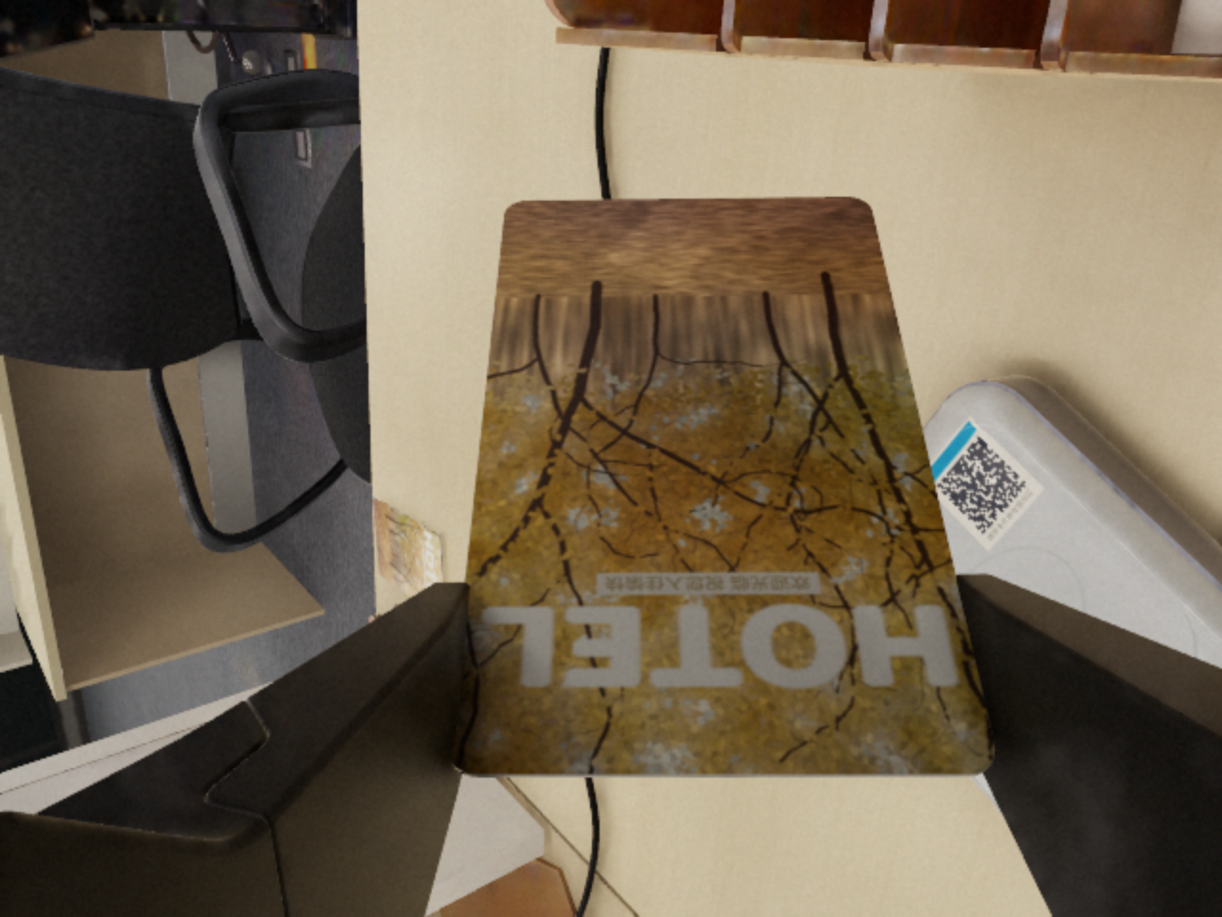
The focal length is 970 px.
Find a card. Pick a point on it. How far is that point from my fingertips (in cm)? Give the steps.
Where the fingertips would meet: at (698, 623), depth ≈ 11.1 cm
Card: at (634, 469), depth ≈ 11.6 cm
Ahead = object depth - fingertip depth = 11.6 - 11.1 = 0.5 cm
Right of the fingertips ≈ -0.7 cm
Down from the fingertips ≈ -1.8 cm
Straight-line distance = √(ahead² + right² + down²) = √(0.5² + (-0.7)² + (-1.8)²) = 2.0 cm
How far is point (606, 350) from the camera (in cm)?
12.7
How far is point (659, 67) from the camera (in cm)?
34.0
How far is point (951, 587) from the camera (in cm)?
10.6
